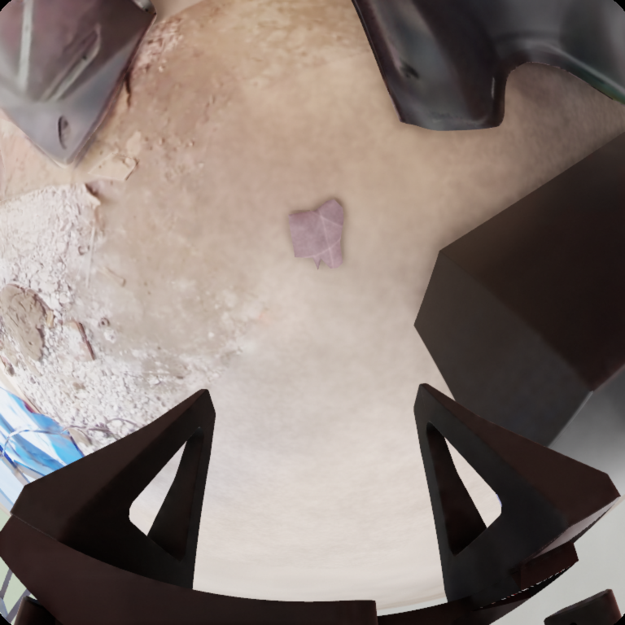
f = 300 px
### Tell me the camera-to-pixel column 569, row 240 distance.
16.4 cm

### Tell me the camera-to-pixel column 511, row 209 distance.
24.5 cm

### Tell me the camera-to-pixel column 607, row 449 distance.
13.1 cm

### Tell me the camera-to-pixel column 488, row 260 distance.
21.5 cm

